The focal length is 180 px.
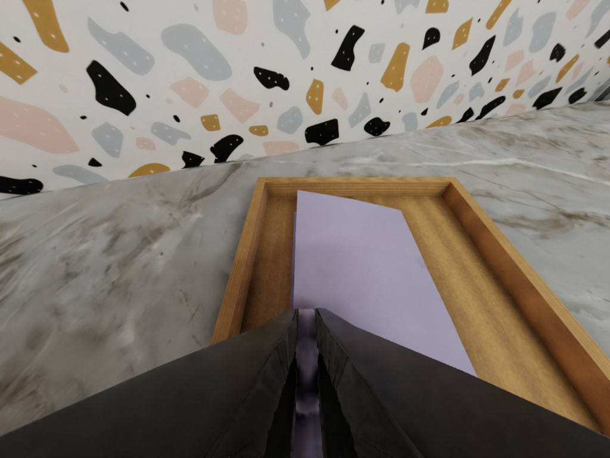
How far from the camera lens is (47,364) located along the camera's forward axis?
10.7 centimetres

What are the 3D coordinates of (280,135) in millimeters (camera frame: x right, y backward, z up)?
(-37, -278, 142)

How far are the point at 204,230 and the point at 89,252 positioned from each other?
9.3 cm

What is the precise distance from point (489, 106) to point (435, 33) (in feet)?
0.723

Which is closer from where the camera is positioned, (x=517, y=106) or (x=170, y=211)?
(x=170, y=211)

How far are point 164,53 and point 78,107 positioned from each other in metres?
0.107

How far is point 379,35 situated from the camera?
0.228 meters

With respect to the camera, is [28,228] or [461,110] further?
[461,110]

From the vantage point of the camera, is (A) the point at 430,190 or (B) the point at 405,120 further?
(B) the point at 405,120

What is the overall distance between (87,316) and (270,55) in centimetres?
29.1

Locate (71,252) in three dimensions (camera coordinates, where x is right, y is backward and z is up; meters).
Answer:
(-0.198, -0.156, -0.020)

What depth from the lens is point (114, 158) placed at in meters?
0.233

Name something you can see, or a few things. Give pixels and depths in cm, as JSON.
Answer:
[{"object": "wooden tray", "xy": [397, 189], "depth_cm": 18.0}]

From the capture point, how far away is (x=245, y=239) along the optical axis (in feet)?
0.433

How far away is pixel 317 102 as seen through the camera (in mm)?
262

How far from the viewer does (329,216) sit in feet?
0.459

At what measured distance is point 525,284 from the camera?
0.371 ft

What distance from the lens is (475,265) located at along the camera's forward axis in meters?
0.136
